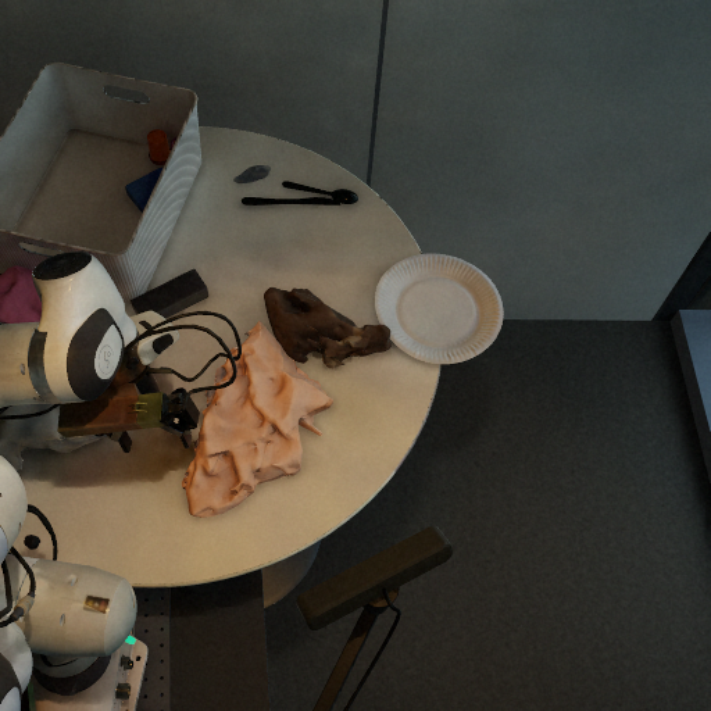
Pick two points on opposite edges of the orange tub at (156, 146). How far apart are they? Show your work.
True size ≈ 5.9 cm
Opposite edges: (155, 129), (161, 161)
Size in pixels = √((161 − 155)² + (161 − 129)²) = 33 px
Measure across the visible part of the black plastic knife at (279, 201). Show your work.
True size ≈ 17.6 cm
Opposite edges: (241, 201), (334, 201)
Size in pixels = 334 − 241 = 93 px
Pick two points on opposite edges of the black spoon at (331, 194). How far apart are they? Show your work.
True size ≈ 13.7 cm
Opposite edges: (287, 188), (358, 198)
Size in pixels = √((358 − 287)² + (198 − 188)²) = 72 px
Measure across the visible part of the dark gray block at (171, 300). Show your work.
True size ≈ 5.6 cm
Opposite edges: (162, 283), (177, 312)
Size in pixels = √((177 − 162)² + (312 − 283)²) = 33 px
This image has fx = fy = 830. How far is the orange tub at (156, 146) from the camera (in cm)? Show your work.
Depth = focal length × true size ÷ size in pixels = 830 × 5.9 ÷ 33 = 148.4 cm
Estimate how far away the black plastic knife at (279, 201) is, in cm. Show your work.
Depth = focal length × true size ÷ size in pixels = 830 × 17.6 ÷ 93 = 157.1 cm
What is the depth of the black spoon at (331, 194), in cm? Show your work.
Depth = focal length × true size ÷ size in pixels = 830 × 13.7 ÷ 72 = 157.9 cm
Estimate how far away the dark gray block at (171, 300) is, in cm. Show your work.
Depth = focal length × true size ÷ size in pixels = 830 × 5.6 ÷ 33 = 140.8 cm
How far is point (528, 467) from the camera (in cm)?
253.6
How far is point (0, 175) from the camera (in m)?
1.442
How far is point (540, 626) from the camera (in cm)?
230.5
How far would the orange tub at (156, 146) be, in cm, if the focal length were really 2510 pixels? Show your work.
Depth = focal length × true size ÷ size in pixels = 2510 × 5.9 ÷ 33 = 448.8 cm
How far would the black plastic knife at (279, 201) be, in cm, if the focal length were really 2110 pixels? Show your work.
Depth = focal length × true size ÷ size in pixels = 2110 × 17.6 ÷ 93 = 399.3 cm
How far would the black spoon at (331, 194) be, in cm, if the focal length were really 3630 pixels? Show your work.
Depth = focal length × true size ÷ size in pixels = 3630 × 13.7 ÷ 72 = 690.7 cm
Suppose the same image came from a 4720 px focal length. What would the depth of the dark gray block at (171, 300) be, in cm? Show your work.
Depth = focal length × true size ÷ size in pixels = 4720 × 5.6 ÷ 33 = 801.0 cm
